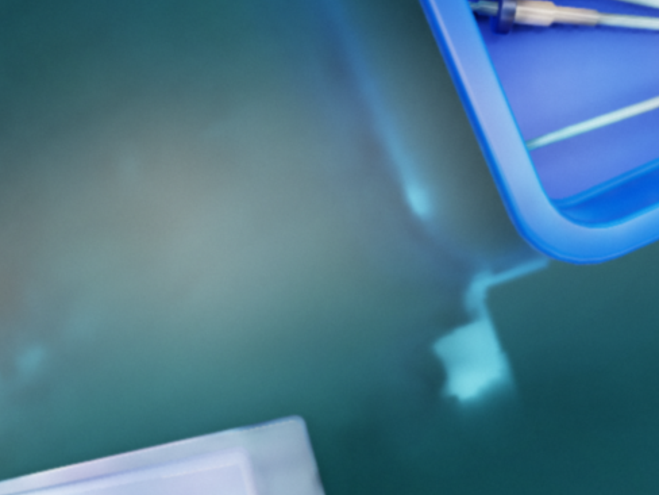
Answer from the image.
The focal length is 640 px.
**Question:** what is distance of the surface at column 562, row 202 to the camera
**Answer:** approx. 21.2 cm

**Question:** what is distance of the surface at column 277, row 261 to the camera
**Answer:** approx. 22.3 cm

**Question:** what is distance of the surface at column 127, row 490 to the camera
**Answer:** approx. 22.8 cm

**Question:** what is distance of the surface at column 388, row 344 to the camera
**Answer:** approx. 22.3 cm

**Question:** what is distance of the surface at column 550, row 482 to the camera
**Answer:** approx. 22.4 cm

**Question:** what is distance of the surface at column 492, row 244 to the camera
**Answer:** approx. 21.7 cm

